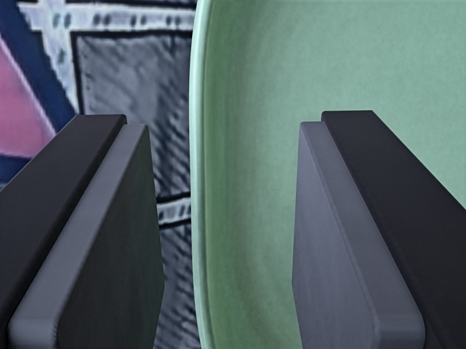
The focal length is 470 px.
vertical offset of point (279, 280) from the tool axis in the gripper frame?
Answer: 1.7 inches down.
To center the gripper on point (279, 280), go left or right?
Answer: Right.
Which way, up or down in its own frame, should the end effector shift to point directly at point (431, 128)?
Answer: Down.
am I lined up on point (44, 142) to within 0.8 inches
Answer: No.
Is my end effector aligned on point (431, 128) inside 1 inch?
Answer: No.
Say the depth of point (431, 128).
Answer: About 5.3 inches.
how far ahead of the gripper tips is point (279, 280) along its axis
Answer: About 1.5 inches.
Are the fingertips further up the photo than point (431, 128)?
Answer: No.
